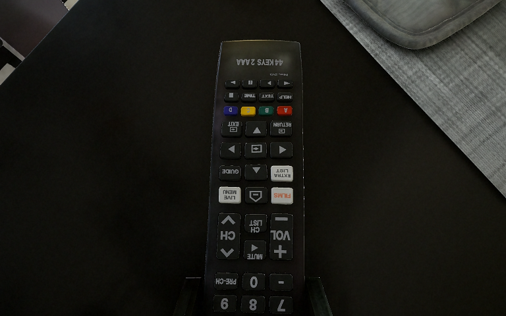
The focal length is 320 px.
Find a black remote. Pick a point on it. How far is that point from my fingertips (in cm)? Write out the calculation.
Where the fingertips would meet: at (253, 291), depth ≈ 14.6 cm
Black remote: at (267, 234), depth ≈ 14.1 cm
Forward = object depth - fingertip depth = 14.1 - 14.6 = -0.5 cm
Right of the fingertips ≈ 0.6 cm
Down from the fingertips ≈ -2.7 cm
Straight-line distance = √(forward² + right² + down²) = √((-0.5)² + 0.6² + (-2.7)²) = 2.8 cm
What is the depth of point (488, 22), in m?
0.236
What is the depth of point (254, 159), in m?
0.149
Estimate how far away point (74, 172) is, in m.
0.205
